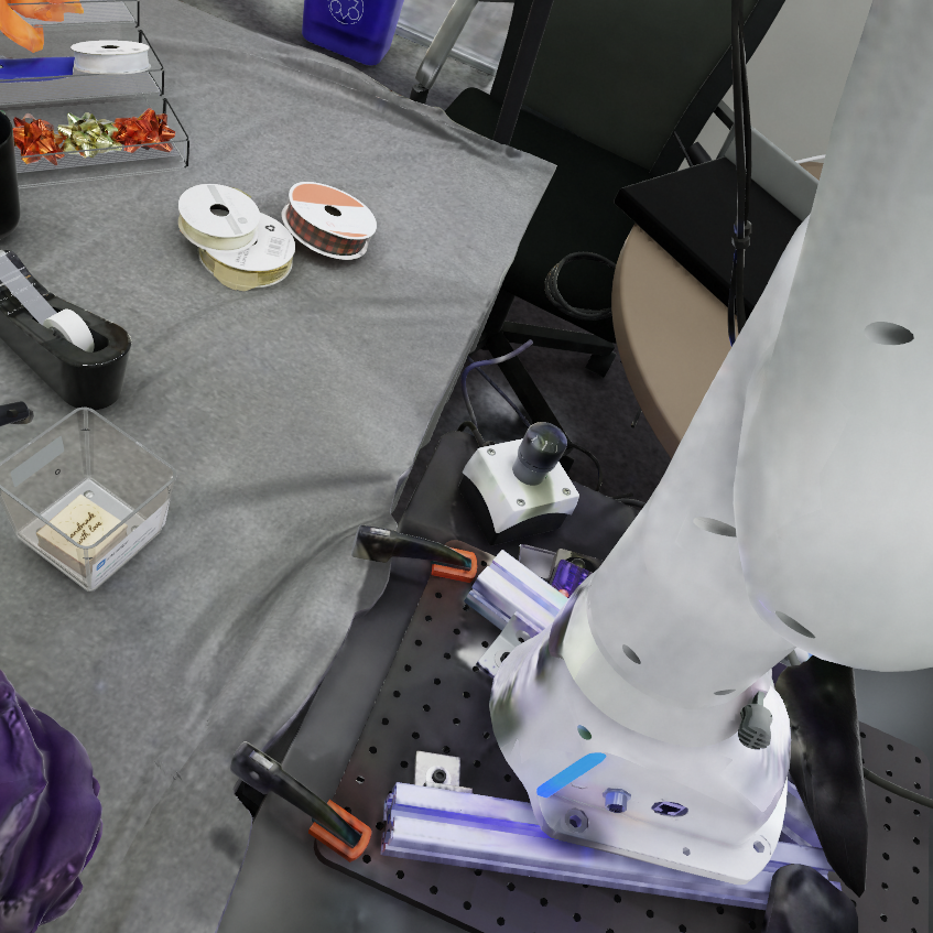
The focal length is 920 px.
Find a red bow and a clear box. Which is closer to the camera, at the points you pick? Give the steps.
Red bow: pixel (133, 131), depth ≈ 99.6 cm
Clear box: pixel (68, 446), depth ≈ 72.9 cm
Comparison: 72.9 < 99.6
Answer: clear box
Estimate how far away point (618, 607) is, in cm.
50.9
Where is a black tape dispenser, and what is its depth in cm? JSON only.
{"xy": [3, 302], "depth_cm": 80.0}
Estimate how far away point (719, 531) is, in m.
0.468
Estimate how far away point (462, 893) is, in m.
0.641
